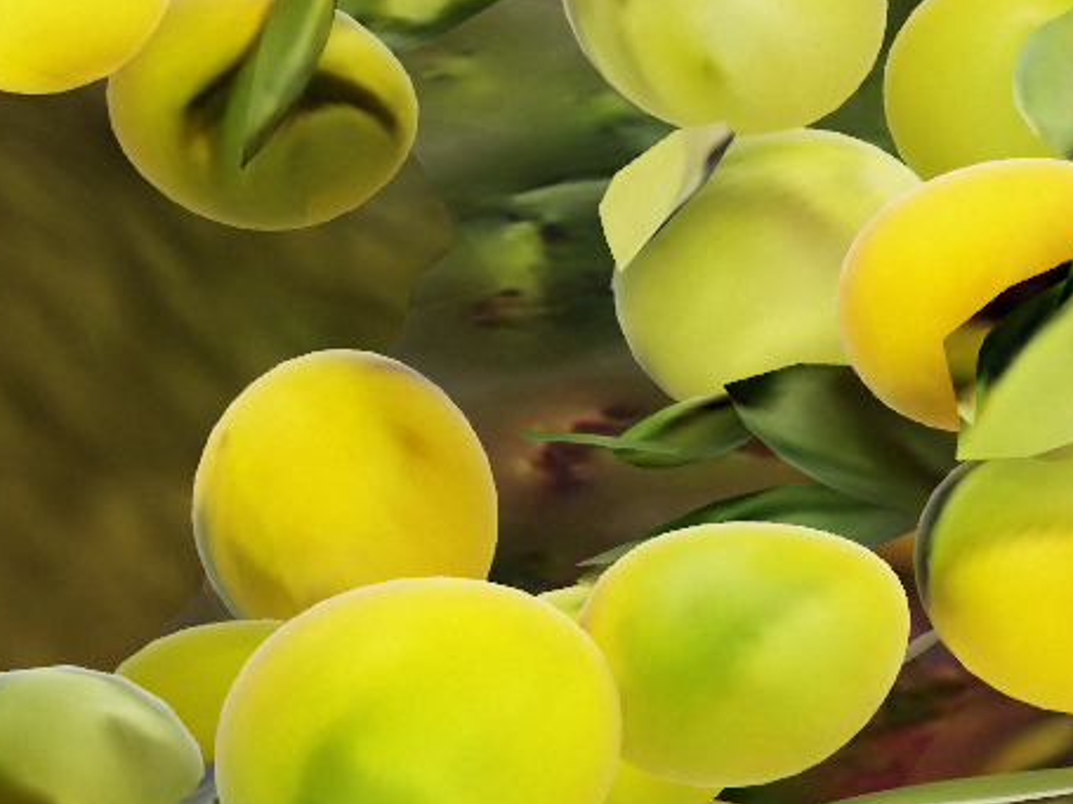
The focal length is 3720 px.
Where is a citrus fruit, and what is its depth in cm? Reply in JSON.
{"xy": [744, 651], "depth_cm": 52.7}
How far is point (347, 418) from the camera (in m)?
0.638
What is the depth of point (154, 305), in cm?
87.0
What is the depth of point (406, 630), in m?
0.521
